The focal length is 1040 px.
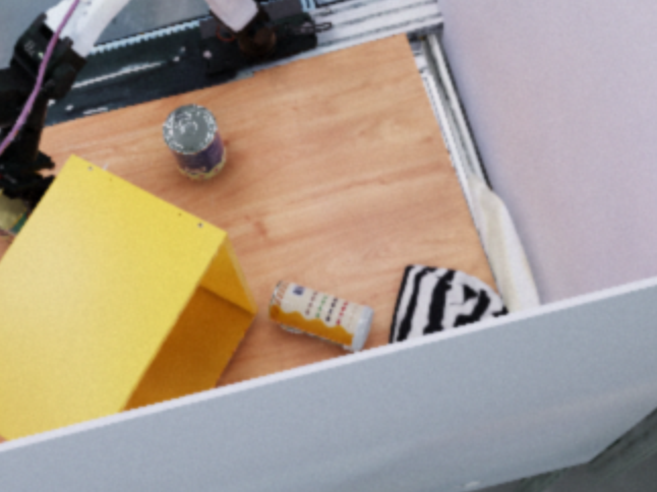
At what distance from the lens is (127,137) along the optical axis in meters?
1.73

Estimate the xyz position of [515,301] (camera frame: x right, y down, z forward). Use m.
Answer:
(0.277, 0.083, 1.562)

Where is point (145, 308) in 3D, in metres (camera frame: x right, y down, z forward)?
(-0.225, 0.076, 1.262)

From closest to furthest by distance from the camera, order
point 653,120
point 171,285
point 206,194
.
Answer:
point 653,120
point 171,285
point 206,194

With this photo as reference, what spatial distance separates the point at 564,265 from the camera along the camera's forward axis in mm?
1406

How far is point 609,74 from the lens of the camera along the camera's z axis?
1.04 m

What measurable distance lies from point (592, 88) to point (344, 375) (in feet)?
1.85

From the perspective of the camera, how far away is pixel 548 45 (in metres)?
1.22

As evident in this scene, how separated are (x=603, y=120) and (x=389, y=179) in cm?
61.3

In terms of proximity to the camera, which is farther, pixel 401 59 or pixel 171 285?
pixel 401 59

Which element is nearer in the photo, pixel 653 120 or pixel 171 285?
pixel 653 120

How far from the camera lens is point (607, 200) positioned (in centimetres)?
115.3

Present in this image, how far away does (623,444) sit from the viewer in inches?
75.14

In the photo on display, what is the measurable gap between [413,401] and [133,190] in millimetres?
627

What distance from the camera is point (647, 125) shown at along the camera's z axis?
976 mm

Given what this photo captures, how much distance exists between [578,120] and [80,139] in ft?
2.94

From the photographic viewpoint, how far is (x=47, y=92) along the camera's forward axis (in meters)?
1.34
